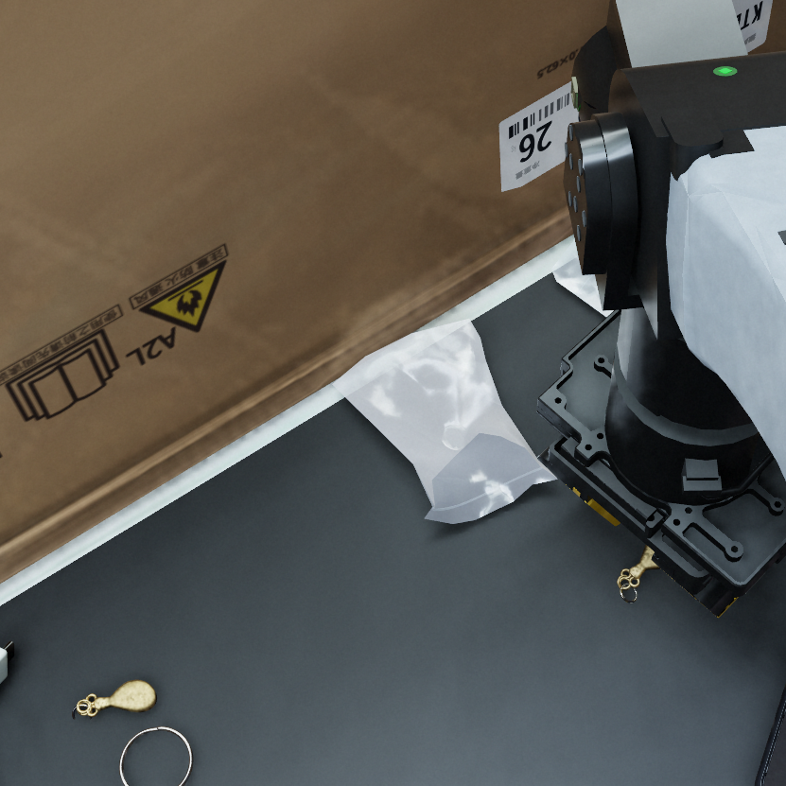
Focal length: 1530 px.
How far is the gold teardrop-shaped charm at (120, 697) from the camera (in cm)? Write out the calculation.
Actual size ≈ 3.0 cm
Endpoints: (77, 703), (156, 693)
Apparent size = √((156 − 77)² + (703 − 693)²) = 80 px
Distance from the camera = focal length × actual size ÷ apparent size = 1530 × 3.0 ÷ 80 = 57.4 cm
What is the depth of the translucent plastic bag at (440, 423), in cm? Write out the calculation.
Actual size ≈ 8.7 cm
Endpoints: (395, 341), (489, 512)
Apparent size = √((489 − 395)² + (512 − 341)²) = 195 px
Distance from the camera = focal length × actual size ÷ apparent size = 1530 × 8.7 ÷ 195 = 68.3 cm
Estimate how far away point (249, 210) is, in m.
0.545
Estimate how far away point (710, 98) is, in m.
0.371
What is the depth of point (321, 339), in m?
0.635
